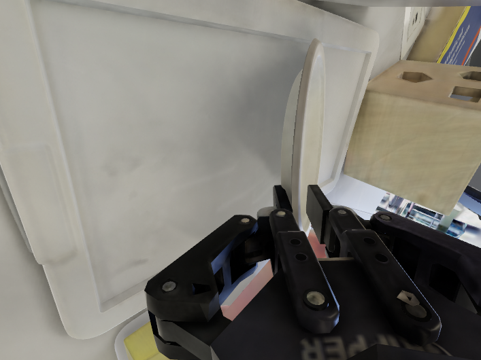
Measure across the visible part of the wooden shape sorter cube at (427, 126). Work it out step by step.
Physical size ≈ 18.7 cm
Edge pixels: (399, 196), (453, 64)
Size in the image = √((453 − 399)² + (196 − 64)²) = 143 px
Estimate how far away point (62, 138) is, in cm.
10.8
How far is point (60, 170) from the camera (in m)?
0.107
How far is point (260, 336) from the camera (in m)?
0.068
